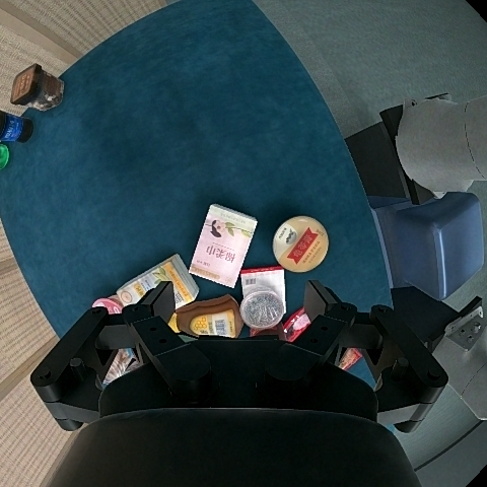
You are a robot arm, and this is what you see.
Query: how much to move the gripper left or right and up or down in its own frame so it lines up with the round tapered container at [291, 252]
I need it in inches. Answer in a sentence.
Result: Move the gripper 2.7 inches to the right and 0.4 inches down.
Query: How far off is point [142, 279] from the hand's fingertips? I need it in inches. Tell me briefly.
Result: 8.8 inches away.
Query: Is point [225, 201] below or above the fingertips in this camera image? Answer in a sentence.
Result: In the camera image, point [225, 201] is above the fingertips.
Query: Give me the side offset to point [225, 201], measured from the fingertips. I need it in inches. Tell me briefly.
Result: Roughly 0.8 inches to the left for point [225, 201].
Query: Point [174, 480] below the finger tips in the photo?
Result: Yes.
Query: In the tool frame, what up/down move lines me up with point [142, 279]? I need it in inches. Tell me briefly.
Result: You'd move 2.3 inches down.
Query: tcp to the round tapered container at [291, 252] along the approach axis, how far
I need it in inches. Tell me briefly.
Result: I'd say 5.9 inches.
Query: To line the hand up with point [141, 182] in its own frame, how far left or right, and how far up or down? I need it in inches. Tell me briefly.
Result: Move 6.0 inches to the left and 3.4 inches up.
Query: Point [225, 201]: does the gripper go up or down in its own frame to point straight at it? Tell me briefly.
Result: Move the gripper up.
